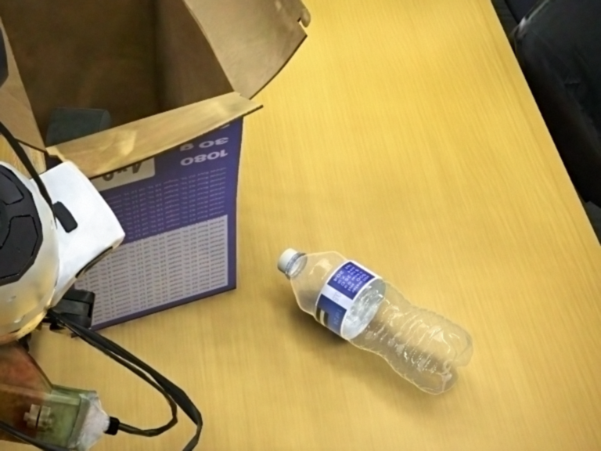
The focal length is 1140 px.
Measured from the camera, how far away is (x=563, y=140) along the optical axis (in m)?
1.557

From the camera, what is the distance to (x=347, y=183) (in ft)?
4.040

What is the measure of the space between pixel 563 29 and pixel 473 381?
53.0 cm

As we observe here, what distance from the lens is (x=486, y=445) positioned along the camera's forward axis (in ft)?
3.286

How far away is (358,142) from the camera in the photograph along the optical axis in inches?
50.38

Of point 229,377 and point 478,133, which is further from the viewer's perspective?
point 478,133

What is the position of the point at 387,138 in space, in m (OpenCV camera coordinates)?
(0.098, -0.098, 1.288)

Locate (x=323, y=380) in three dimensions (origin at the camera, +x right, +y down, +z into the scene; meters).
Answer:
(0.021, 0.141, 1.044)

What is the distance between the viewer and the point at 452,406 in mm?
1030

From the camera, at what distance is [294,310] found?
43.35 inches

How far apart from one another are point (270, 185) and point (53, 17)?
287mm

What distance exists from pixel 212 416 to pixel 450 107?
511 mm

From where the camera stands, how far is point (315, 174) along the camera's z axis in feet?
4.067

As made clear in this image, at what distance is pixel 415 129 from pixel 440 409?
388 millimetres

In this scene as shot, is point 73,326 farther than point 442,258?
No

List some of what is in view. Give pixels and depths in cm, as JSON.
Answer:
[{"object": "clear plastic water bottle", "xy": [372, 325], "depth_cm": 102.5}]

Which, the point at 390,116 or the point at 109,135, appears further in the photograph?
the point at 390,116

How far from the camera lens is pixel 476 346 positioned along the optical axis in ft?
3.544
